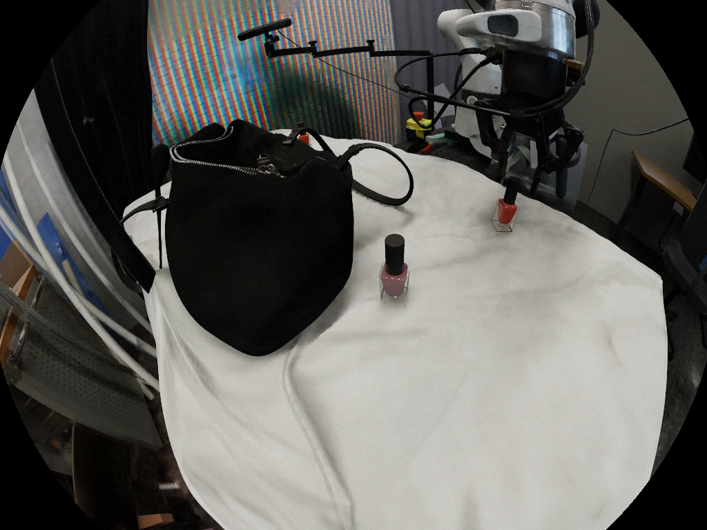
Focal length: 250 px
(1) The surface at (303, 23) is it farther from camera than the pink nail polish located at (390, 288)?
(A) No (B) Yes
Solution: (B) Yes
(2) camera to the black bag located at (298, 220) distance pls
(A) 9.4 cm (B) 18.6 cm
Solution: (B) 18.6 cm
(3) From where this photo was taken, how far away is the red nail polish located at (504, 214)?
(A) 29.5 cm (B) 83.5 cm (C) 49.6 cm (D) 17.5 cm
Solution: (A) 29.5 cm
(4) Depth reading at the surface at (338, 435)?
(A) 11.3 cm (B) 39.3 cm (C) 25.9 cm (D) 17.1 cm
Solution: (D) 17.1 cm
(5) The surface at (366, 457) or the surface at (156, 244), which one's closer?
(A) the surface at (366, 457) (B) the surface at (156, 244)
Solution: (A) the surface at (366, 457)
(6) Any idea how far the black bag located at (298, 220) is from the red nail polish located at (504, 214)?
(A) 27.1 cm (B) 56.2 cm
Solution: (A) 27.1 cm
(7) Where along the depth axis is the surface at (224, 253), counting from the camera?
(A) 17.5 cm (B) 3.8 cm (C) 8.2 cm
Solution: (A) 17.5 cm
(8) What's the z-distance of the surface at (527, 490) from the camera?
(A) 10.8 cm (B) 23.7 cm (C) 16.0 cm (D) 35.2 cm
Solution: (A) 10.8 cm
